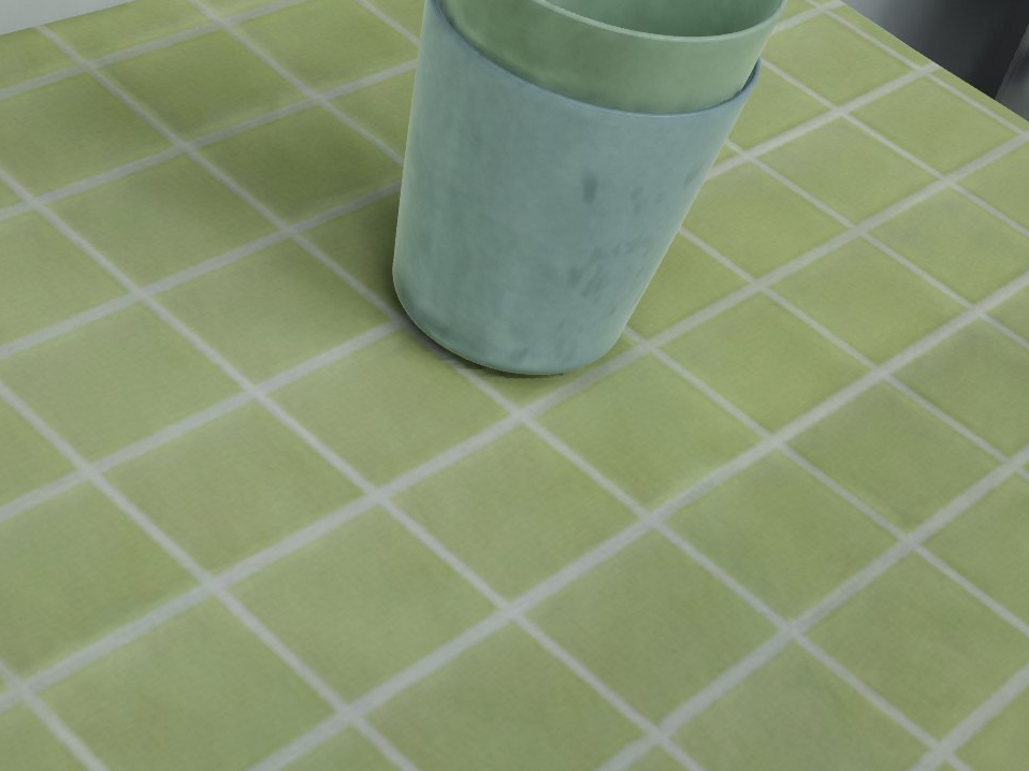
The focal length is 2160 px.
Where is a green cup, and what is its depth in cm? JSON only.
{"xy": [701, 4], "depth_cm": 49.7}
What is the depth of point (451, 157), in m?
0.469
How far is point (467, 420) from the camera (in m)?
0.487
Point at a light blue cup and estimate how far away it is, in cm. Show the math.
Position in the image: (547, 221)
Edges: (406, 142), (679, 228)
Apparent size = sqrt((679 - 406)**2 + (228 - 142)**2) = 286 px
Real size ~ 6.4 cm
Distance from the camera = focal length * real size / apparent size = 2160 * 6.4 / 286 = 48.3 cm
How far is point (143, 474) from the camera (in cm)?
44.9
